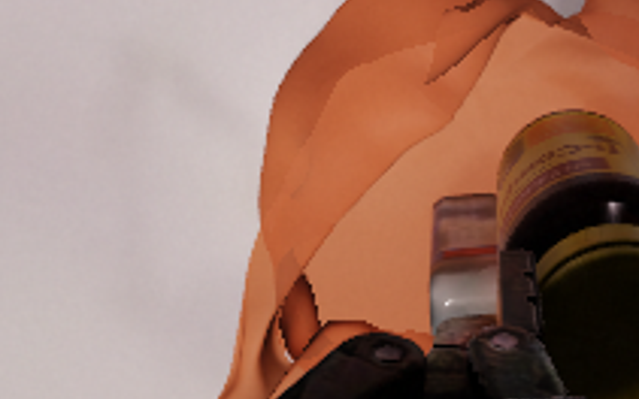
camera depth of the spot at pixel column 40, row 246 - 449 mm
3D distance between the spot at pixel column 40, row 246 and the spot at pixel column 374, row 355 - 361 mm
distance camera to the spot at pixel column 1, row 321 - 468 mm
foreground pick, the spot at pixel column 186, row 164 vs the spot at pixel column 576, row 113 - the spot at pixel column 576, row 113
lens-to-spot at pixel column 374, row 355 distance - 121 mm
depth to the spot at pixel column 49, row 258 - 451 mm
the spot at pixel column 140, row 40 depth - 402 mm
